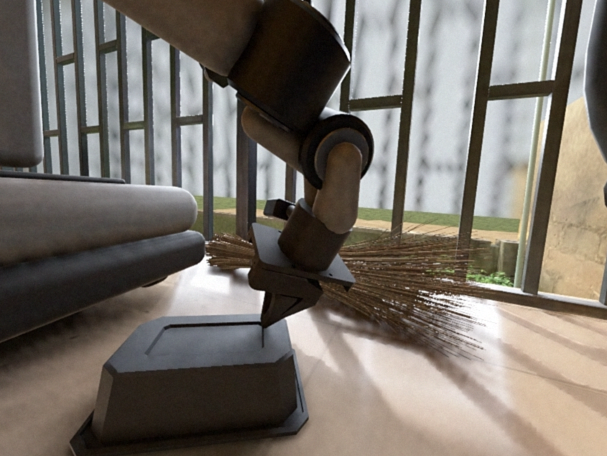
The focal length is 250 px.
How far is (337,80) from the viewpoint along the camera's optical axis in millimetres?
154

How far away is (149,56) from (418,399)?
1.22 m

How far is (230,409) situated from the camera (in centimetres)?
21.8

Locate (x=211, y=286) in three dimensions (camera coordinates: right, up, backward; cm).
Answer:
(-19.4, -12.0, -53.4)

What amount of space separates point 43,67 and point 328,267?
174.8cm

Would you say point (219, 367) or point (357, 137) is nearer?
point (357, 137)

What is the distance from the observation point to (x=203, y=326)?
281mm

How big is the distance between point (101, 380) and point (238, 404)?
0.11m

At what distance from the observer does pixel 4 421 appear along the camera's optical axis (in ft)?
0.72

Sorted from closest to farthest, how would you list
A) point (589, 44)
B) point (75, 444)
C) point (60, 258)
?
point (589, 44) < point (75, 444) < point (60, 258)

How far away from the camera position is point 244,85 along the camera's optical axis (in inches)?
5.59

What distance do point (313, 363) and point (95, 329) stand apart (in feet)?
1.01

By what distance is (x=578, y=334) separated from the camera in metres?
0.42

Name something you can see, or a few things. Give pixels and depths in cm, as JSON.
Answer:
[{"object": "brown straw broom", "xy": [365, 276], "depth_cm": 43.1}, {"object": "dark grey plastic tub", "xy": [186, 365], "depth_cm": 21.6}]

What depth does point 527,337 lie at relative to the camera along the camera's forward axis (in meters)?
0.40

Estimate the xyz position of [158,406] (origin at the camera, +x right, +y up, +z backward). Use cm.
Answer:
(-11.6, -14.1, -20.8)

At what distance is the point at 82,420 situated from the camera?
0.22m
